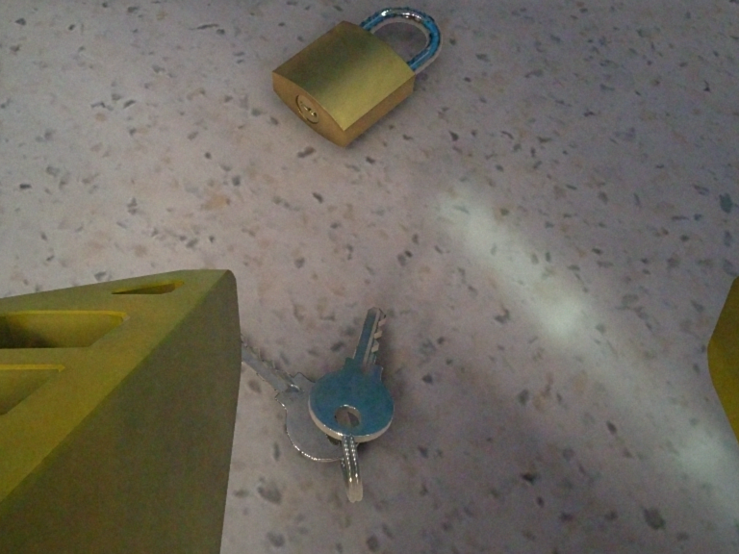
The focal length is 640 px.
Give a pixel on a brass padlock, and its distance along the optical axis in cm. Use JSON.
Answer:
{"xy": [340, 88], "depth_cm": 14.6}

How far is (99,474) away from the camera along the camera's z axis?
0.031 metres

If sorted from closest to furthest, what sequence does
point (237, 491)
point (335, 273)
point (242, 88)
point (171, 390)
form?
point (171, 390) → point (237, 491) → point (335, 273) → point (242, 88)

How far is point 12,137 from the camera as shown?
0.149 metres

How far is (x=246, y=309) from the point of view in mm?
134

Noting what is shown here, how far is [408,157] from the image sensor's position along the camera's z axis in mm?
153

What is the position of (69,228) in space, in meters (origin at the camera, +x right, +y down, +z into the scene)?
(-0.067, -0.011, 0.139)

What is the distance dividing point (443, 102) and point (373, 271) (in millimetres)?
50

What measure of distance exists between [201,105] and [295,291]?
5.6 centimetres

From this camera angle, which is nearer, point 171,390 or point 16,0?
point 171,390

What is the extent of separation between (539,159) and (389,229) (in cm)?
4.1

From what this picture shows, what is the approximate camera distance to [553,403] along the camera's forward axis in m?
0.130

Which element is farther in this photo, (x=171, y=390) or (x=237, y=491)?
(x=237, y=491)

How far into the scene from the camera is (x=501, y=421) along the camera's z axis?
5.02 inches

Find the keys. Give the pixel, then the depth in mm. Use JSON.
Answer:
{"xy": [352, 389], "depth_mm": 116}

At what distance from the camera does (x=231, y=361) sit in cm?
6.9

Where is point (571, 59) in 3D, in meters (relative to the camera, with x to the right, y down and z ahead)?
(0.052, -0.056, 0.169)

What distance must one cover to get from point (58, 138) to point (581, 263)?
124 millimetres

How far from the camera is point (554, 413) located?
0.129 meters
